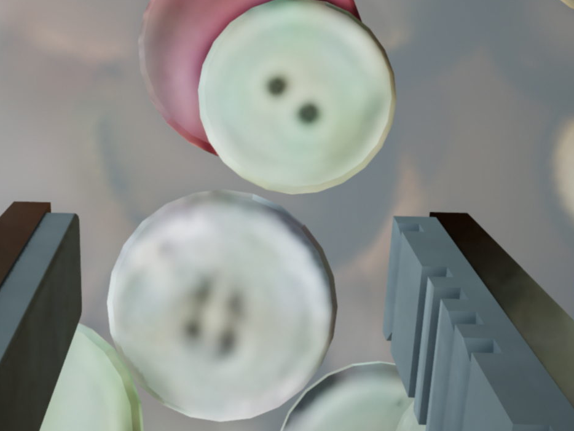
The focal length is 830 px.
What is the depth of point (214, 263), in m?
0.093
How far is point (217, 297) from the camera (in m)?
0.093
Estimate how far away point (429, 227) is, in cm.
7.5
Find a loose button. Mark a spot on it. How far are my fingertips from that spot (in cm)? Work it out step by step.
Where the fingertips would meet: at (237, 267), depth ≈ 8.1 cm
Loose button: at (252, 324), depth ≈ 9.3 cm
Forward = object depth − fingertip depth = 9.3 − 8.1 = 1.2 cm
Right of the fingertips ≈ 0.2 cm
Down from the fingertips ≈ 0.7 cm
Total distance = √(forward² + right² + down²) = √(1.2² + 0.2² + 0.7²) = 1.4 cm
